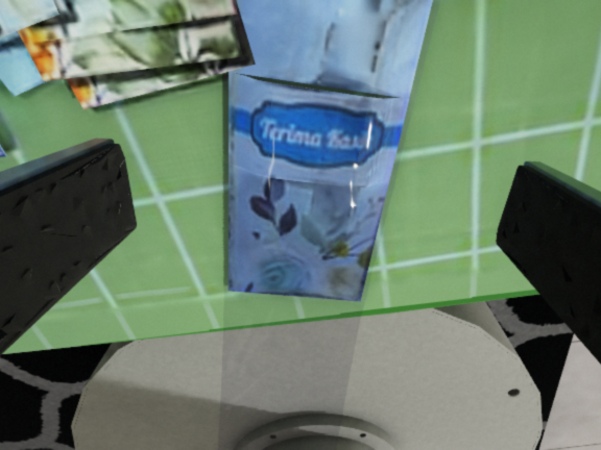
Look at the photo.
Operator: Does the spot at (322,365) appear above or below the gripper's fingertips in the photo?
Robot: below
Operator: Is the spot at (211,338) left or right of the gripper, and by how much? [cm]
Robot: left by 9.8 centimetres
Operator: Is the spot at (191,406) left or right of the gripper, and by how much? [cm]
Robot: left by 13.2 centimetres
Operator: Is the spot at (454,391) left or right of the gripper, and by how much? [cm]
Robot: right by 12.4 centimetres
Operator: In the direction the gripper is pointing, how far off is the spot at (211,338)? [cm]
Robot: 14.3 centimetres
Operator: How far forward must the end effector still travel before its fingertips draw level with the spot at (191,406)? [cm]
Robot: 14.8 centimetres
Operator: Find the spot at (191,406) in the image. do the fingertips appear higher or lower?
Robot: higher
